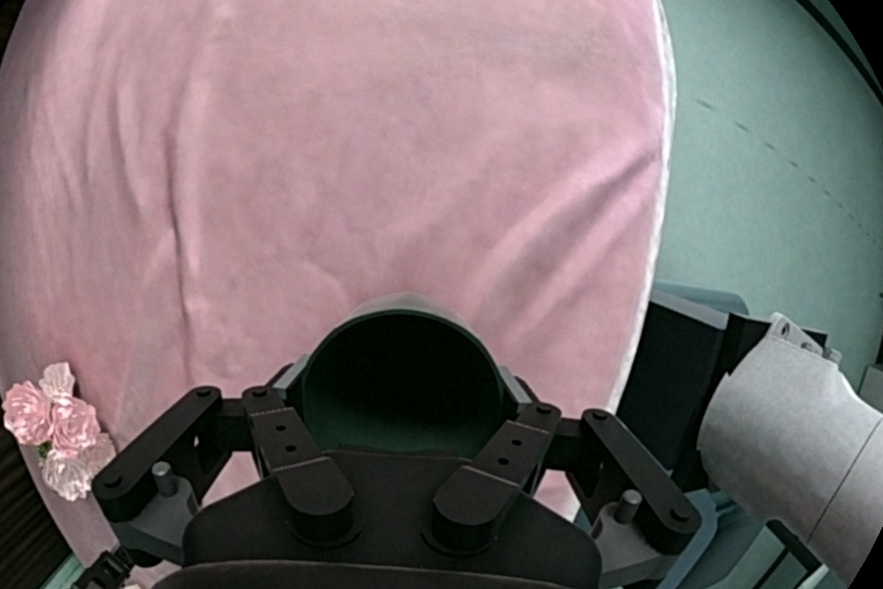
> In the wrist camera image, what side-to-side and up-down translation aligns the tool tip with the pink artificial flower bouquet at [75, 437]?
Left by 28.4 cm, then down by 8.4 cm
> In this picture, how far from the camera is the pink artificial flower bouquet at [75, 437]?
18.5 cm
